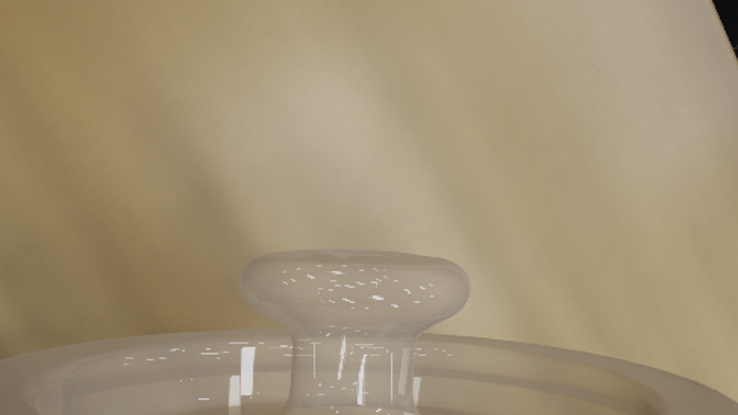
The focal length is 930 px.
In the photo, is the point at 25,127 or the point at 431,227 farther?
the point at 431,227

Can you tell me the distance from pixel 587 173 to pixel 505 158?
0.078ft

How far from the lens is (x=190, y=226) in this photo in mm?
184

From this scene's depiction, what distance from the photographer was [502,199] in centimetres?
21.5

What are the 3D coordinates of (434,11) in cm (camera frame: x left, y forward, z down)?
(-1.5, 20.9, -4.4)

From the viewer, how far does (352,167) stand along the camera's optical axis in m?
0.199

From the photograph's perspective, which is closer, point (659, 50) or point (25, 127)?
point (25, 127)

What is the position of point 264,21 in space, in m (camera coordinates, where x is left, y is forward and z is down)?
(0.021, 0.192, -0.038)

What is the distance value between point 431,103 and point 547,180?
3.5 cm

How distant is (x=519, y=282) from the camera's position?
0.215m

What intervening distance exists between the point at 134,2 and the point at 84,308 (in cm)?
5.9

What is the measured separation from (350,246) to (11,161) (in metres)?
0.068

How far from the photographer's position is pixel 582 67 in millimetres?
226

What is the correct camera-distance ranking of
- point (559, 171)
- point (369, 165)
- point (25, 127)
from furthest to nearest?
point (559, 171) → point (369, 165) → point (25, 127)

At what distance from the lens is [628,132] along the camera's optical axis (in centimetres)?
23.1

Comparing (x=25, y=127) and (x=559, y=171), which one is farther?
(x=559, y=171)

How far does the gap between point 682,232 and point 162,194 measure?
0.133m

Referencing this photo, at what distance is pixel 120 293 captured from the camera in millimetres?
177

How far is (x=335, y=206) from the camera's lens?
0.646 feet

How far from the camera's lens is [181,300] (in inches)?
7.16

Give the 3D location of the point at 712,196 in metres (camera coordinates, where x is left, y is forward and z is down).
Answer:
(-0.091, 0.243, -0.003)

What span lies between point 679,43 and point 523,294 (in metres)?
0.081

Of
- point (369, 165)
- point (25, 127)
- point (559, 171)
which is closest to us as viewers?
point (25, 127)
